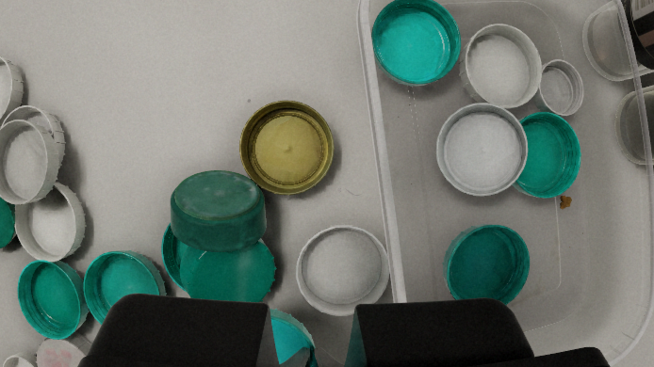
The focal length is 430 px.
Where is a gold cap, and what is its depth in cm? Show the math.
Location: (298, 141)
Endpoints: (239, 148), (334, 148)
Span in pixels = 334 − 239 = 95 px
Real span ≈ 4.1 cm
Distance = focal length × real span ÷ span in pixels = 430 × 4.1 ÷ 95 = 18.6 cm
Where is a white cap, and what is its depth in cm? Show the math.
Location: (352, 254)
Endpoints: (300, 292), (383, 247)
Span in pixels = √((383 − 300)² + (292 − 247)²) = 94 px
Real span ≈ 4.1 cm
Distance = focal length × real span ÷ span in pixels = 430 × 4.1 ÷ 94 = 18.8 cm
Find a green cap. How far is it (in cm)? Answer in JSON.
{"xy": [420, 51], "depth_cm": 19.4}
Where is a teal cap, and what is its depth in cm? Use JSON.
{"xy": [492, 274], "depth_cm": 18.9}
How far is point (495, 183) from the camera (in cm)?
18.2
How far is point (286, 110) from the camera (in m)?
0.192
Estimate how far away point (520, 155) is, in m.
0.179
